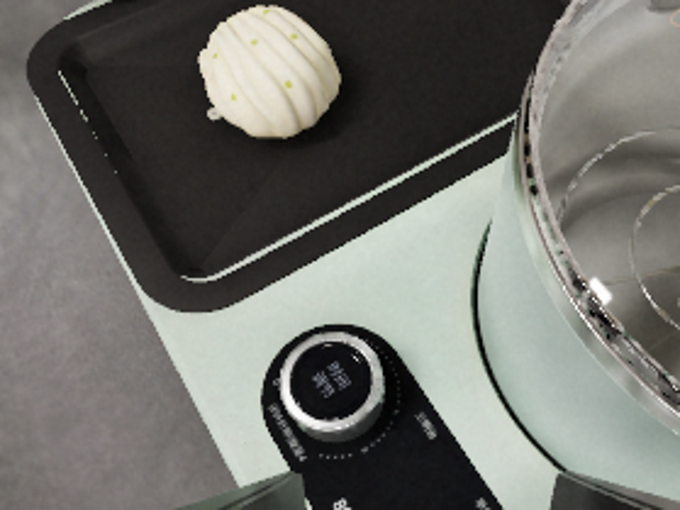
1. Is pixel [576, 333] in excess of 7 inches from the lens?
No.
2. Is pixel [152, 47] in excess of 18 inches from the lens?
No.
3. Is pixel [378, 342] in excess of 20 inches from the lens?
No.
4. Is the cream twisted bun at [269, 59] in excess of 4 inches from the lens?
Yes.
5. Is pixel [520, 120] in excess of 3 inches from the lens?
Yes.
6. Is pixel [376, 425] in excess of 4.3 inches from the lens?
Yes.
